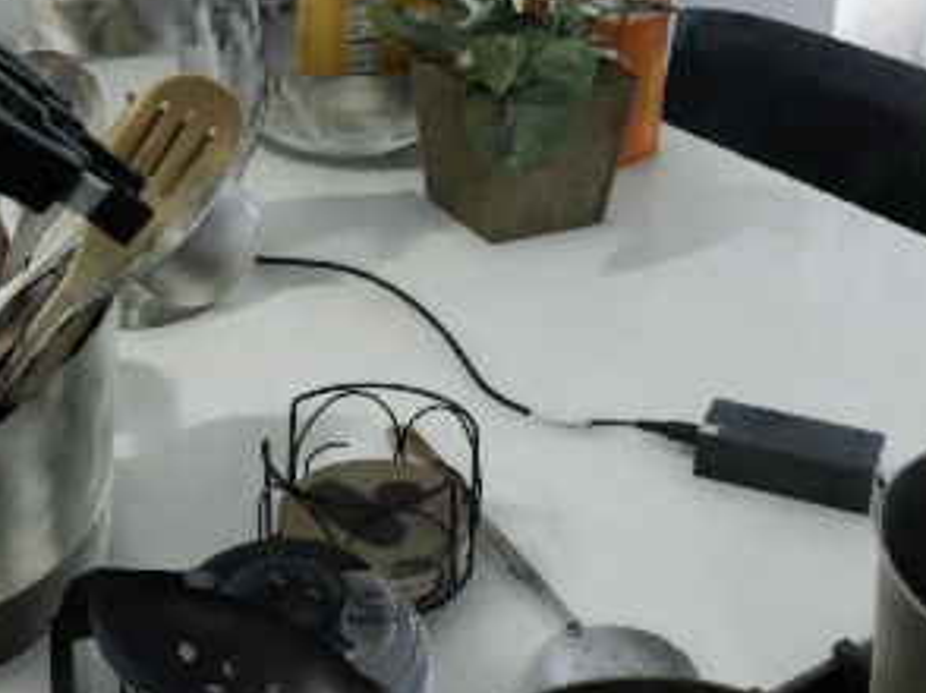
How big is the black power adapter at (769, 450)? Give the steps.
Real size ≈ 10.9 cm
Endpoints: (696, 433), (878, 475)
Size in pixels = √((878 - 696)² + (475 - 433)²) = 187 px
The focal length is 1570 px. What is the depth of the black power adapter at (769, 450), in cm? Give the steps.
Depth = focal length × real size / size in pixels = 1570 × 10.9 / 187 = 91.5 cm
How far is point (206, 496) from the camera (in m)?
0.92
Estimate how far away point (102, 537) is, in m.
0.84
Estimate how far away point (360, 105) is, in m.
1.36
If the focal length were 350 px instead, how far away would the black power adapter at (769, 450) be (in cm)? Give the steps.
Depth = focal length × real size / size in pixels = 350 × 10.9 / 187 = 20.4 cm
